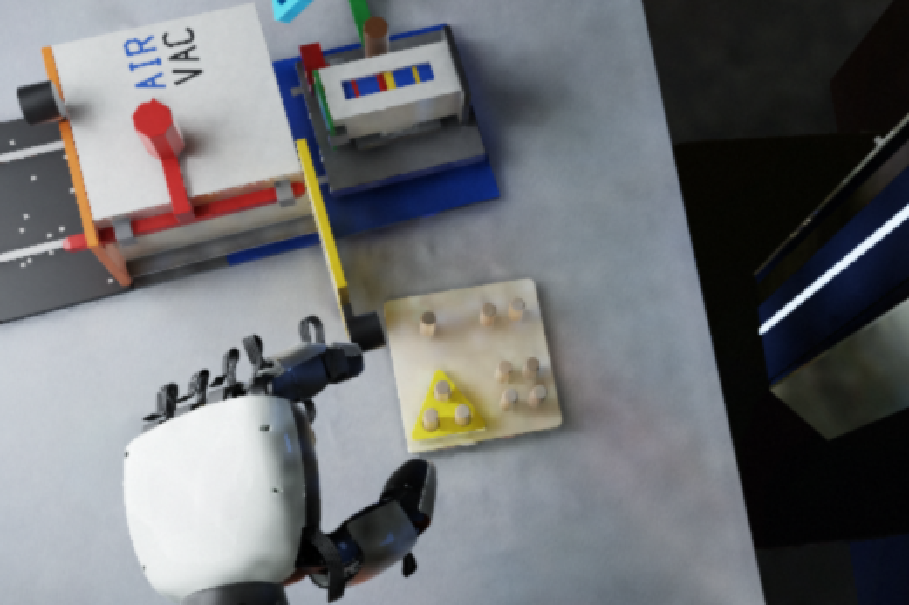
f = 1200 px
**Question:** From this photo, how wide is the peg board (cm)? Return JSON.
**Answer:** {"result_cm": 11}

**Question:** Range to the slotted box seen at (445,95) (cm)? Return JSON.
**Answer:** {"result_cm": 81}

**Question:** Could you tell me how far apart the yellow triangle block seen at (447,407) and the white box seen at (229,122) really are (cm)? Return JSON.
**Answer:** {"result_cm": 23}

